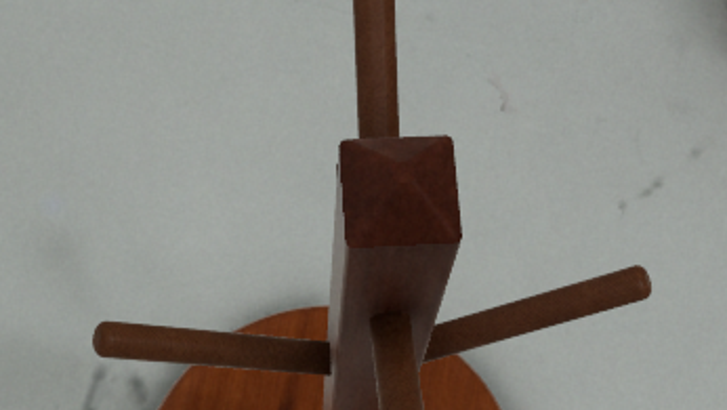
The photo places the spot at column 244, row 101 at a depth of 0.613m.
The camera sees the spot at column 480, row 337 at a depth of 0.358m.
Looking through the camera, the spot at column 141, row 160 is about 0.602m away.
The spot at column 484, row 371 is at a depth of 0.576m.
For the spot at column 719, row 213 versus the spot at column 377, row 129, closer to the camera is the spot at column 377, row 129.
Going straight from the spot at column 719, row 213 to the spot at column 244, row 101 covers 0.208m.
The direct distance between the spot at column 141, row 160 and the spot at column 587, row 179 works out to 0.188m.
